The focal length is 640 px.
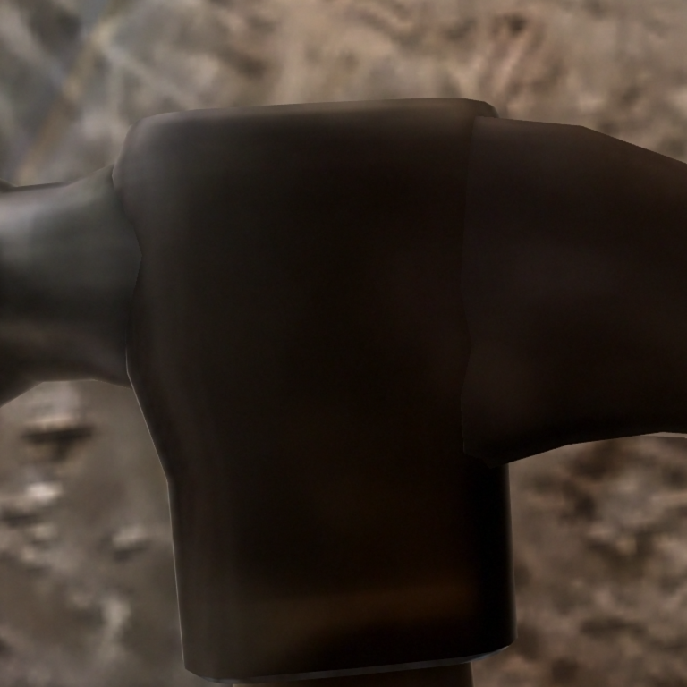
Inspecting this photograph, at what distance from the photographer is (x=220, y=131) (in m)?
0.055

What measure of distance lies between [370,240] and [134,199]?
0.068ft

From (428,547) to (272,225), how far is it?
3.0cm

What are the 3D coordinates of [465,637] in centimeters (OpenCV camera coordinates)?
(1.0, 2.5, 5.4)

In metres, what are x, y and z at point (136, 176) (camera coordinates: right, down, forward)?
(-0.018, -0.014, 0.055)

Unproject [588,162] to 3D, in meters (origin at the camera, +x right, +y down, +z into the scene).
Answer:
(0.022, -0.016, 0.056)

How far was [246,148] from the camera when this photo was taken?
5.5 cm

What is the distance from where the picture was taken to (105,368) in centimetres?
6.0

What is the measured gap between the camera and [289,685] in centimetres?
5.6

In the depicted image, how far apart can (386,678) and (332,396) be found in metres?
0.026

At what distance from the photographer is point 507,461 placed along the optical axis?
5.5 cm

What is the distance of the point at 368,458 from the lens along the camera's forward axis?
54 mm

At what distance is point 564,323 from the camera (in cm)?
5.5

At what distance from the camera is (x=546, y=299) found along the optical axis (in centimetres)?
5.5

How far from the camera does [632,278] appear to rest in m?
0.055

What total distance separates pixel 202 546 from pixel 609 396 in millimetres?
37

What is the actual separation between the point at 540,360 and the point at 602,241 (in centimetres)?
1.2
